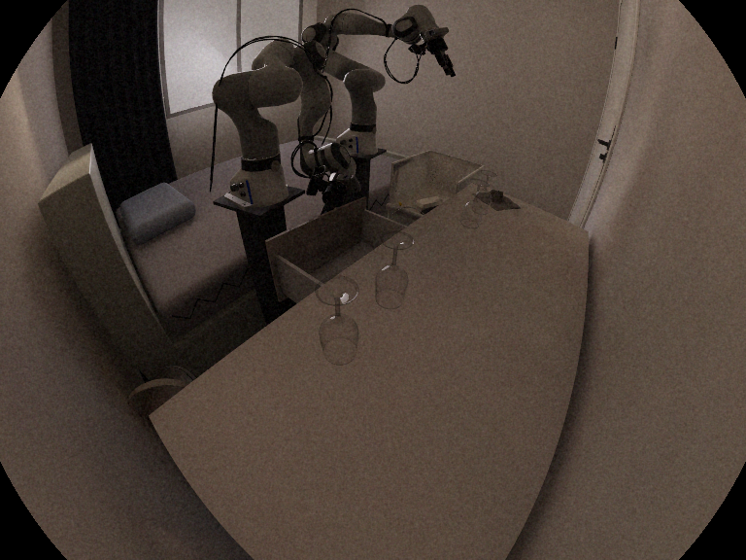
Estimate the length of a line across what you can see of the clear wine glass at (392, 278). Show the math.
Physical size ~ 13.7 cm
Edges: (389, 309), (398, 230)
Apparent size = sqrt((398 - 389)**2 + (309 - 230)**2) = 80 px
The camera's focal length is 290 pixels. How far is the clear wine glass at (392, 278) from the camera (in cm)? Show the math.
Distance = focal length * physical size / apparent size = 290 * 13.7 / 80 = 49.7 cm
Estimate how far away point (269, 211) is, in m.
0.75
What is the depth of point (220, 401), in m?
0.34
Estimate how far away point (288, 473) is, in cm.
28.0
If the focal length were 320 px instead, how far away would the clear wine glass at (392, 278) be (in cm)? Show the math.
Distance = focal length * physical size / apparent size = 320 * 13.7 / 80 = 54.8 cm
